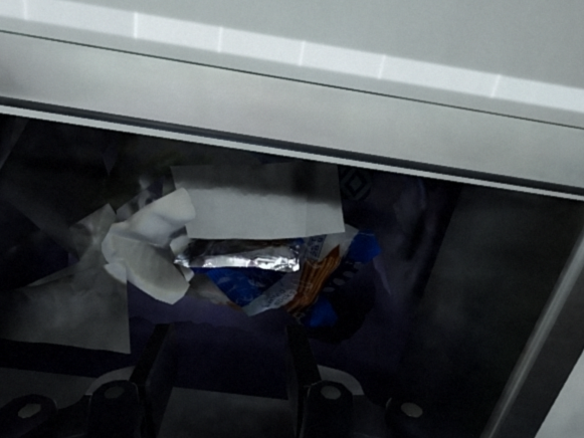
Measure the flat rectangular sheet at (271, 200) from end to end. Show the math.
Actual span ≈ 10.6 cm
Edge pixels: (192, 203), (340, 198)
Apparent span = sqrt((340 - 192)^2 + (203 - 198)^2) = 148 px
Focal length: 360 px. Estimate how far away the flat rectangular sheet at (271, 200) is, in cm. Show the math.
Distance = focal length * actual span / apparent span = 360 * 10.6 / 148 = 25.8 cm
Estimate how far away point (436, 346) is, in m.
0.185
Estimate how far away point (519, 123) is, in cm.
10.1
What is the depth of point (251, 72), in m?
0.097
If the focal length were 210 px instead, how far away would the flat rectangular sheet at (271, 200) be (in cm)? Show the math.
Distance = focal length * actual span / apparent span = 210 * 10.6 / 148 = 15.0 cm
